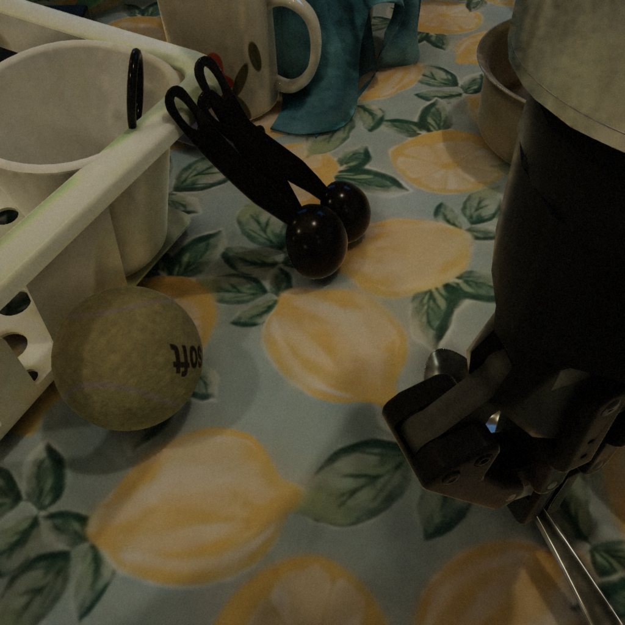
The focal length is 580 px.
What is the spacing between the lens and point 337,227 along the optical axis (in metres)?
0.330

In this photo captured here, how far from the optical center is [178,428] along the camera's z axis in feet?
0.937

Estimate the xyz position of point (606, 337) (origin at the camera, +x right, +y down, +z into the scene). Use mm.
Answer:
(60, 5, 117)

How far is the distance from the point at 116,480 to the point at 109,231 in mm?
121

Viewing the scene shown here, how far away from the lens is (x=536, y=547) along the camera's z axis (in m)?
0.242

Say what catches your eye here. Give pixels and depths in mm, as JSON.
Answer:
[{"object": "ball", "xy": [103, 361], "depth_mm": 237}, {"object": "silver utensil", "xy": [551, 530], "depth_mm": 226}, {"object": "black measuring spoons", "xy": [350, 209], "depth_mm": 345}]

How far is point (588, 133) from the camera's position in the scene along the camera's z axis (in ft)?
0.298

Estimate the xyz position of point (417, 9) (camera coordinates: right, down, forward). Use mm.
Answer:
(89, -257, 488)

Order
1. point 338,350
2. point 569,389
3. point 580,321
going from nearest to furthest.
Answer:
1. point 580,321
2. point 569,389
3. point 338,350

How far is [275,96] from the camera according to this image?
18.47 inches

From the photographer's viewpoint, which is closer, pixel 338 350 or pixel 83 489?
pixel 83 489

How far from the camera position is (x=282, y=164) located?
318 mm

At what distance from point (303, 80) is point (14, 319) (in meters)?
0.277

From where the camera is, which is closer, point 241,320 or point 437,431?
point 437,431

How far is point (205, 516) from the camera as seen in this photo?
0.256 m

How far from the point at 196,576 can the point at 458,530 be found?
0.369ft

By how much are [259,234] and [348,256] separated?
6.2cm

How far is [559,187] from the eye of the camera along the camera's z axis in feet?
0.359
